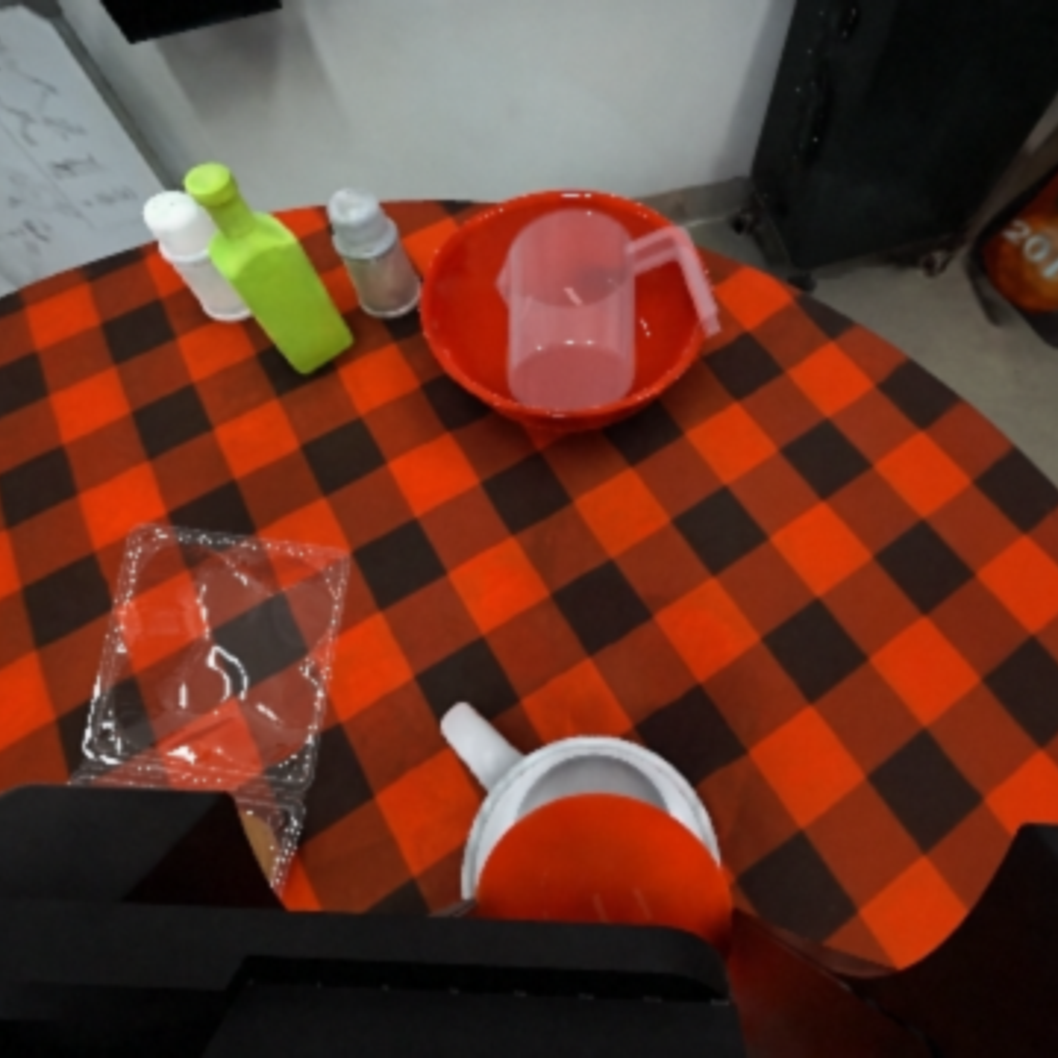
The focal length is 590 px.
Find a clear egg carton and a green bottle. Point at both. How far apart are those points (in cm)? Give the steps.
Clear egg carton: at (257, 618), depth ≈ 30.1 cm
Green bottle: at (280, 260), depth ≈ 31.2 cm
Difference across the image ≈ 18.8 cm
Depth difference = 31.2 - 30.1 = 1.1 cm
Straight-line distance = √(difference across the image² + depth difference²) = √(18.8² + 1.1²) = 18.8 cm
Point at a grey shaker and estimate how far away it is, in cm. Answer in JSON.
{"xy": [392, 286], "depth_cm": 37.5}
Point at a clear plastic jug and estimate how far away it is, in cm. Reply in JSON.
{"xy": [568, 286], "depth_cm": 30.7}
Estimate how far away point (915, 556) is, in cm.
33.2
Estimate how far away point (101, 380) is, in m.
0.376
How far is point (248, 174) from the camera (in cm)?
108.0
